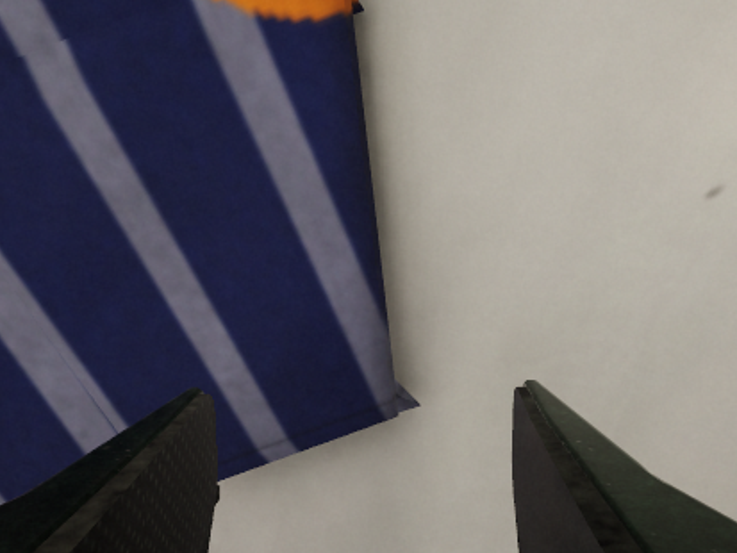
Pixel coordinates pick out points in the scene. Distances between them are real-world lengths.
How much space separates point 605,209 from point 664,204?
12 mm

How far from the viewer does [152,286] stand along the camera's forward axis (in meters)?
0.126

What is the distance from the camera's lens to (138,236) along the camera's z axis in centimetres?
12.2

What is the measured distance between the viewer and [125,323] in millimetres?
129

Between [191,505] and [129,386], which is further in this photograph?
[129,386]

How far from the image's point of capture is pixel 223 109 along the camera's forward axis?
0.113 meters

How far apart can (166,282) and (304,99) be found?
0.130 ft

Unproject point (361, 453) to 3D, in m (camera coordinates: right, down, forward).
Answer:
(-0.001, 0.039, 0.164)

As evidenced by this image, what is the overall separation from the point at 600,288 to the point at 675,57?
4.7 cm

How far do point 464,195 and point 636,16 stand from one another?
4.2 centimetres

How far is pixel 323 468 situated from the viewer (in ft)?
0.541

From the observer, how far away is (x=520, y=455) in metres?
0.080

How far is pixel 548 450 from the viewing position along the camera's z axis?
0.211ft

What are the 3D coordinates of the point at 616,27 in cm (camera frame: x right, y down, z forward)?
(4.2, -4.2, 12.1)

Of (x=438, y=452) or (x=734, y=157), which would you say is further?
(x=438, y=452)

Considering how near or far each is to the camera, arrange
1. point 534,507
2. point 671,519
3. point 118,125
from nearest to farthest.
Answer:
point 671,519 < point 534,507 < point 118,125

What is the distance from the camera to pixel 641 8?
0.120 meters

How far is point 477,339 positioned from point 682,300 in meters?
0.044

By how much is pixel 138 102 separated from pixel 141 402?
5.7 centimetres

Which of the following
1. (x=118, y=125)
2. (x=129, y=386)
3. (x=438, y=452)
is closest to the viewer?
(x=118, y=125)

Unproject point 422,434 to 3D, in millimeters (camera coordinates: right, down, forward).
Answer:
(12, 35, 163)

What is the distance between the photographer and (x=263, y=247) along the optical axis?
12.5 centimetres
